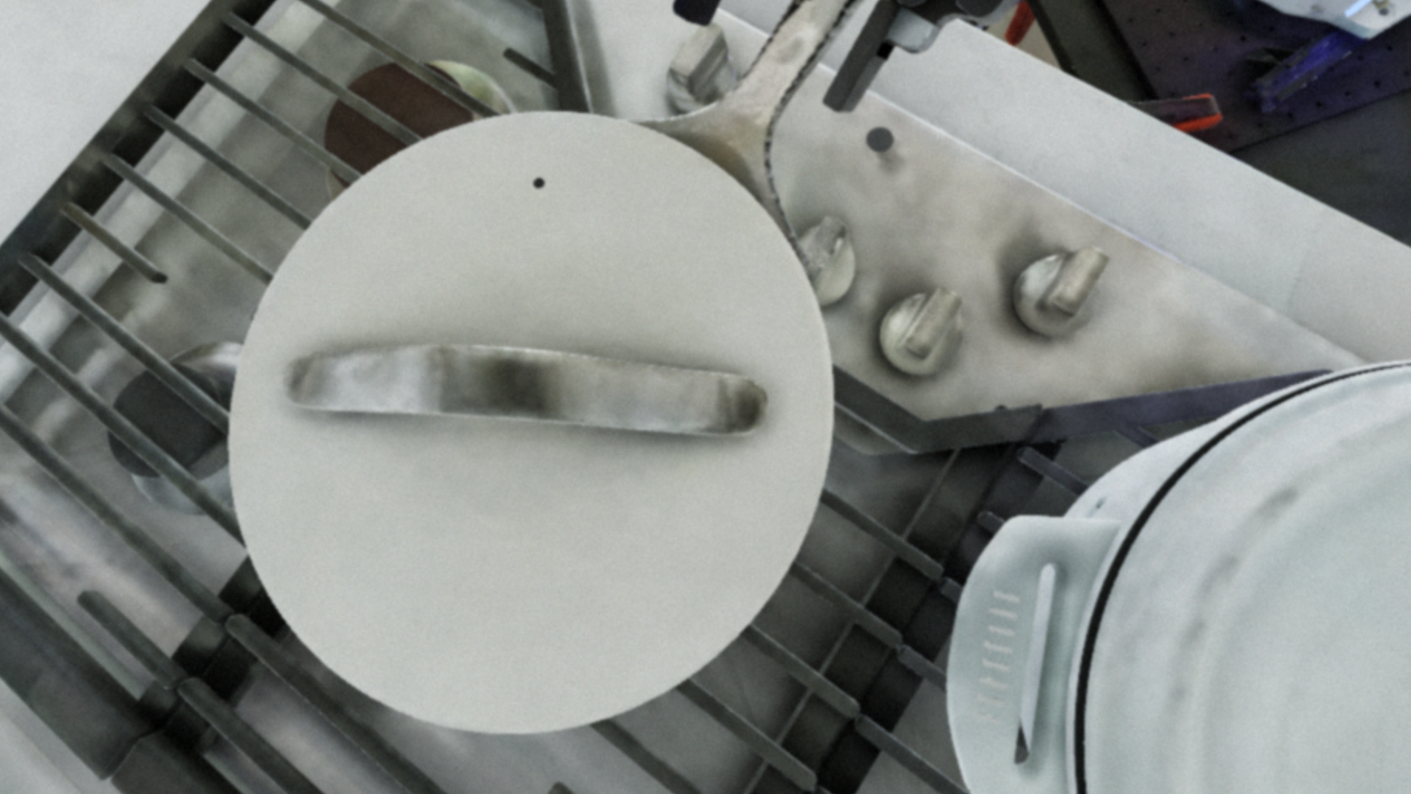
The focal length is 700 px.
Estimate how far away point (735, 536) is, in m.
0.21
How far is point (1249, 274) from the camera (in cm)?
37.5
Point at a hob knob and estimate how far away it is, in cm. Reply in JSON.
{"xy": [924, 333], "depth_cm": 33.4}
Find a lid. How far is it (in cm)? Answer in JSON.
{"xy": [423, 376], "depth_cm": 20.5}
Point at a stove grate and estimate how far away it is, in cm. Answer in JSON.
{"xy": [79, 709], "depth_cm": 33.6}
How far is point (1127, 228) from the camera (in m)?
0.39
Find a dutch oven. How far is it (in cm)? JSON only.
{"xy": [1003, 618], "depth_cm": 21.3}
